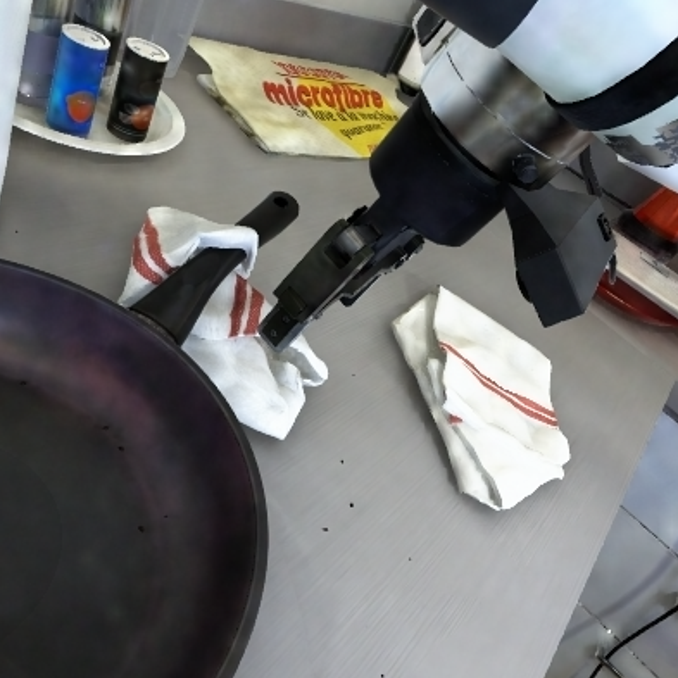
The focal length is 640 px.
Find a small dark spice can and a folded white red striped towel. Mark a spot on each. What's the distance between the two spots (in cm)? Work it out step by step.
Small dark spice can: pixel (145, 75), depth ≈ 60.5 cm
Folded white red striped towel: pixel (471, 359), depth ≈ 61.3 cm
Difference across the image ≈ 41.3 cm
Depth difference = 61.3 − 60.5 = 0.8 cm
Distance = √(difference across the image² + depth difference²) = √(41.3² + 0.8²) = 41.3 cm
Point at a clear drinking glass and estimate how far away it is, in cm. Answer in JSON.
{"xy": [175, 19], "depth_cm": 75.1}
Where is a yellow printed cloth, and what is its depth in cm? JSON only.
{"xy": [302, 114], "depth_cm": 89.2}
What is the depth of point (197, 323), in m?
0.440
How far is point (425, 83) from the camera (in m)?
0.309
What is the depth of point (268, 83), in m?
0.889
